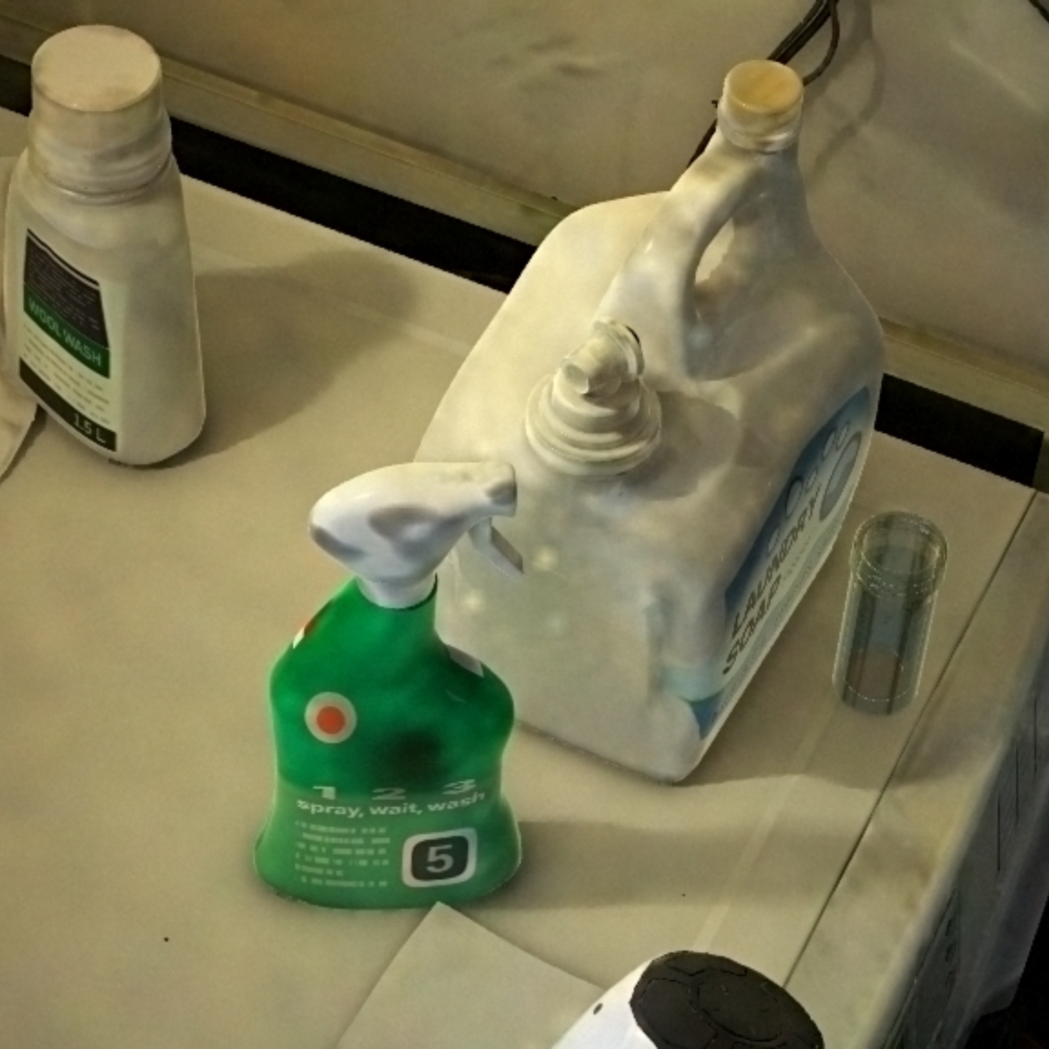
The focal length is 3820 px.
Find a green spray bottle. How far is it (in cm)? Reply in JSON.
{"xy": [385, 782], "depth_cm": 169.0}
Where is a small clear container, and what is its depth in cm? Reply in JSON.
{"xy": [889, 645], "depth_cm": 182.1}
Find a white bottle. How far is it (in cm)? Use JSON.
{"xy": [126, 361], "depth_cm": 185.8}
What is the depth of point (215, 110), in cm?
216.6
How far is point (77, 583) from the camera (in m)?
1.862
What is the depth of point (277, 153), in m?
2.172
